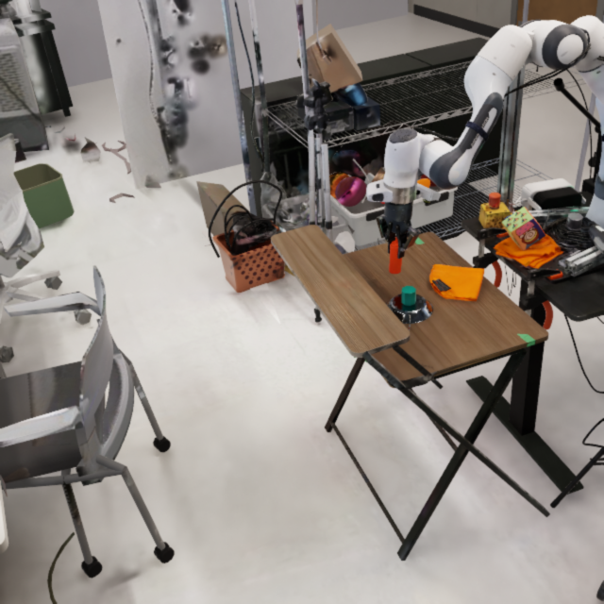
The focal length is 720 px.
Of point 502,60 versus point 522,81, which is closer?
point 502,60

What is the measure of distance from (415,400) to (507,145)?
932mm

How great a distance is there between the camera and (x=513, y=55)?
1.729 metres

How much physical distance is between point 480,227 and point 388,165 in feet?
1.883

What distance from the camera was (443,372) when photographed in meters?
1.760

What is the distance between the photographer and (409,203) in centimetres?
187.1

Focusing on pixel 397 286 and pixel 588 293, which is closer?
pixel 588 293

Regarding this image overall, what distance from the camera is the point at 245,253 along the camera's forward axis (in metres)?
3.247

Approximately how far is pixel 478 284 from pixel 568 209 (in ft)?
1.427

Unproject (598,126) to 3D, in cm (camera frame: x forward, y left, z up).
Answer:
(226.4, -93.9, 55.4)

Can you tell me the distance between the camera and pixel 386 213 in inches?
74.94

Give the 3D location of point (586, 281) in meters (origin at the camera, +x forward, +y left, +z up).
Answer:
(1.957, -0.778, 0.055)

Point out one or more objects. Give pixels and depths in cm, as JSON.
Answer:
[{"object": "orange cloth", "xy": [545, 243], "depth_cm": 207.0}, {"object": "colourful cube", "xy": [524, 229], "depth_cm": 203.5}, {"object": "cable basket", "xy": [264, 264], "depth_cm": 337.1}]

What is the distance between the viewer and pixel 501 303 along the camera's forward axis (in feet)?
6.439

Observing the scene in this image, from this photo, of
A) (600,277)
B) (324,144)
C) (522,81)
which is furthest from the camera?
(324,144)

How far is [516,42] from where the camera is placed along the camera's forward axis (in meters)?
1.724

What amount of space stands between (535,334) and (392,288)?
1.408 feet

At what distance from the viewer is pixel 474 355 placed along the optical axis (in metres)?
1.789
